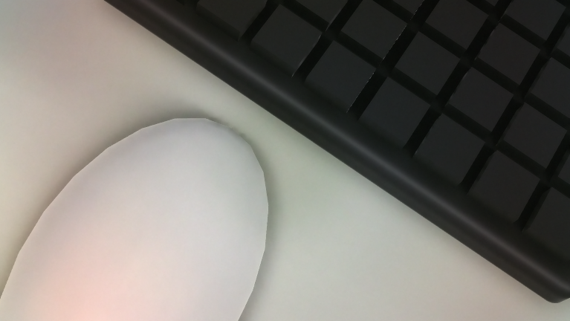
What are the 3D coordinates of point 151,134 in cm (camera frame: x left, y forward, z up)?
(3.6, 25.2, 0.7)

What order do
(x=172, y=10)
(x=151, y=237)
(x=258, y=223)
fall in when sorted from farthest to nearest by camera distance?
(x=172, y=10) > (x=258, y=223) > (x=151, y=237)

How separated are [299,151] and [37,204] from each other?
7.7cm

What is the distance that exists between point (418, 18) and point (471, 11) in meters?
0.02

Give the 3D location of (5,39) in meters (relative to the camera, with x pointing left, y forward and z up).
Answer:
(0.082, 0.276, 0.035)

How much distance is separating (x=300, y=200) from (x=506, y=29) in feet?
0.27

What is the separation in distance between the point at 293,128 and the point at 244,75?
0.86 inches

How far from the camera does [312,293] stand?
0.875 feet

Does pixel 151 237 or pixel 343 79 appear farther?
pixel 343 79

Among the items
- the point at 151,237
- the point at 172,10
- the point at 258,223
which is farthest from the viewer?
the point at 172,10

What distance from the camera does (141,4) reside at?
0.898ft

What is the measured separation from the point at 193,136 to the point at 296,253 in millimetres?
47

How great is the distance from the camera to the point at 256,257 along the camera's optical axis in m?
0.25

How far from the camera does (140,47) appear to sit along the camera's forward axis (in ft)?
0.93

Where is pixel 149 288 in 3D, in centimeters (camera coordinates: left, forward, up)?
(3.3, 22.7, -3.1)

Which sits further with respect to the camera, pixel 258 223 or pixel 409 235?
pixel 409 235

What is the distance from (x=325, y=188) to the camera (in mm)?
279

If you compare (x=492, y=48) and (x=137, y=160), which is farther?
(x=492, y=48)

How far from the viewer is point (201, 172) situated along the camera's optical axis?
0.24m

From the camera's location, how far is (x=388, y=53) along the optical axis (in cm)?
28.3

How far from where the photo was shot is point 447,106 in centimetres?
27.6

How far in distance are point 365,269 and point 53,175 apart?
9.3 centimetres

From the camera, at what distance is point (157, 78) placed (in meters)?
0.28
